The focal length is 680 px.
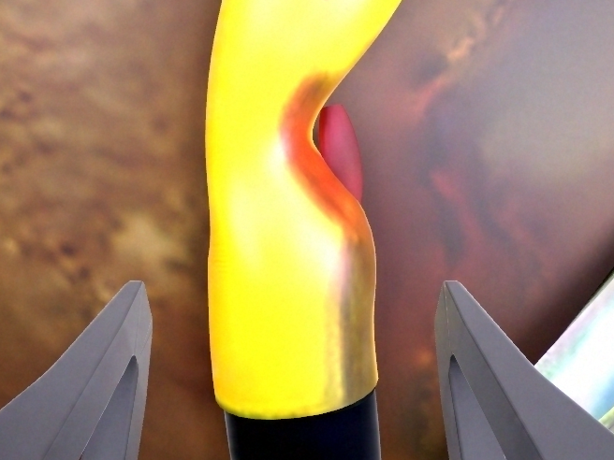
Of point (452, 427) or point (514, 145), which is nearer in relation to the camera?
point (452, 427)

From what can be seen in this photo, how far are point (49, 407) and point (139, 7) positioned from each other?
0.141 meters

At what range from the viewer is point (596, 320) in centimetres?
19.3

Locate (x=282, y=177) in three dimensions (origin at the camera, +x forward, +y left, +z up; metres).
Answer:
(0.172, 0.006, 0.013)

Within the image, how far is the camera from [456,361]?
0.131 m

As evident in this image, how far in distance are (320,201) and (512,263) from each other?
3.00 inches

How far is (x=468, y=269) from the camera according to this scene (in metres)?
0.215

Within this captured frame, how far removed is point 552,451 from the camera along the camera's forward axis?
0.291 ft

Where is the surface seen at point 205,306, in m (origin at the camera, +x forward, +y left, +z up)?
(0.215, 0.032, -0.024)

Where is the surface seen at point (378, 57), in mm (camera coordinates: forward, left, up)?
(205, -22, 52)

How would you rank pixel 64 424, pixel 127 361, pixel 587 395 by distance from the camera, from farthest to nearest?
pixel 587 395 → pixel 127 361 → pixel 64 424

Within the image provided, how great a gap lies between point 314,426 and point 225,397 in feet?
0.082

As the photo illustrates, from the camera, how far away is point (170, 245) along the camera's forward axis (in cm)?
21.2

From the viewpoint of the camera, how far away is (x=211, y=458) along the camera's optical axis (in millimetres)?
223

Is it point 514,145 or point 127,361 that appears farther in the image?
point 514,145

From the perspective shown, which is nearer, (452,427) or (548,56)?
(452,427)

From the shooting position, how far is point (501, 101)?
20.7cm

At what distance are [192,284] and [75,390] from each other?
114 mm

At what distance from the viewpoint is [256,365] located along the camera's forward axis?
0.173 meters

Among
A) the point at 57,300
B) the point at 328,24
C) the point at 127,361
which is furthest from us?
the point at 57,300

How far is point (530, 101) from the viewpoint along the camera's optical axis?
0.681 ft

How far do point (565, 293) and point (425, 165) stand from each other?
0.201ft
